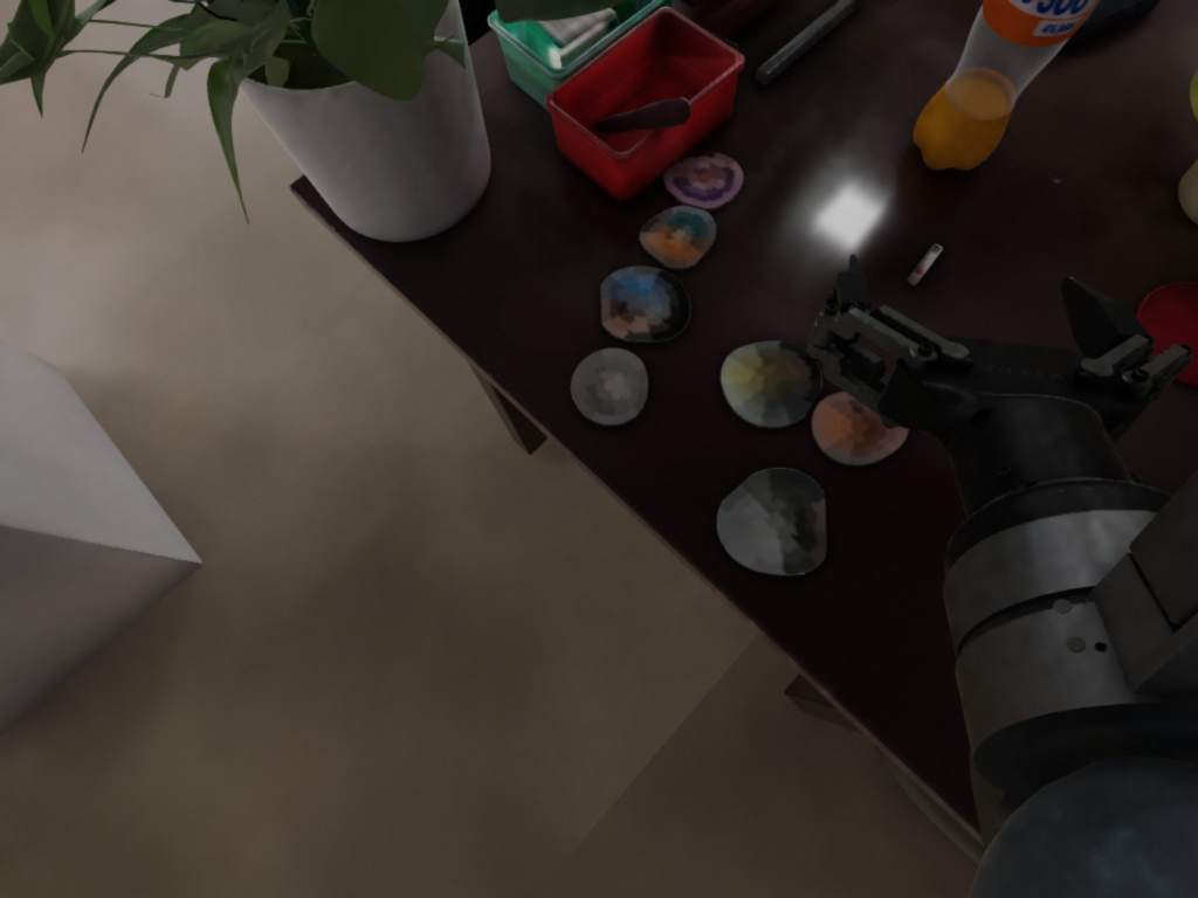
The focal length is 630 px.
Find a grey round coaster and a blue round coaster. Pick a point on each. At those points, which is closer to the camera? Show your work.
Grey round coaster: at (790, 527), depth ≈ 44.6 cm
Blue round coaster: at (625, 301), depth ≈ 50.9 cm
Comparison: 44.6 < 50.9
Closer: grey round coaster
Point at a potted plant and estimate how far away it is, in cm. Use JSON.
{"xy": [403, 167], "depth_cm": 45.8}
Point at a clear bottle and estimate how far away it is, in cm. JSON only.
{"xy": [959, 105], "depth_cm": 47.7}
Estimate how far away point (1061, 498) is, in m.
0.179
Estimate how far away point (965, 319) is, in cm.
49.1
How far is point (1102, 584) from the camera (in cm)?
15.5
